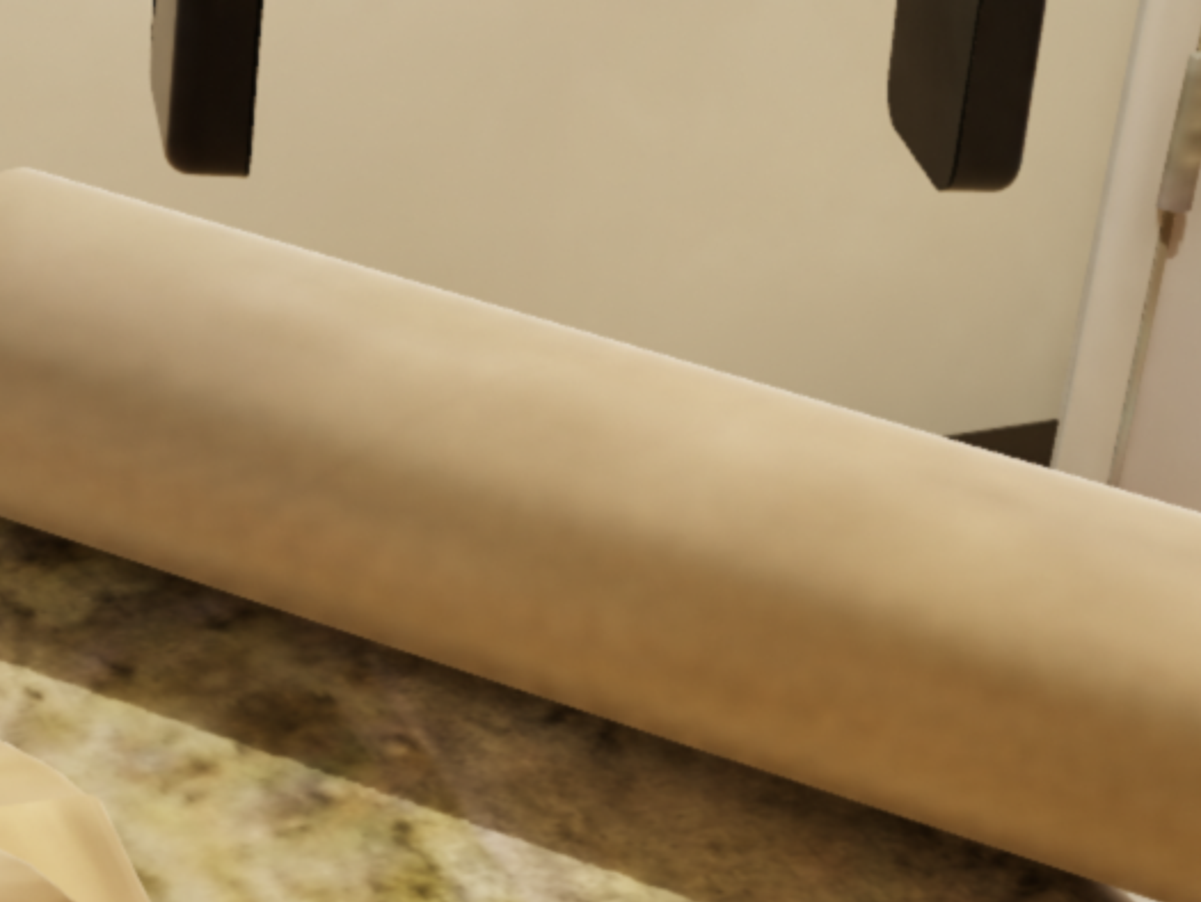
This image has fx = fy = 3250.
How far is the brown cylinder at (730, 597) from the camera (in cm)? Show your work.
Real size ≈ 4.5 cm
Edge pixels: (687, 745), (791, 391)
Size in the image = √((791 - 687)² + (745 - 391)²) = 369 px
Depth = focal length × real size / size in the image = 3250 × 4.5 / 369 = 39.6 cm
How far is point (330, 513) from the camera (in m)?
0.40
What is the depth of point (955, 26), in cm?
28.0
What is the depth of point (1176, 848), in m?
0.37
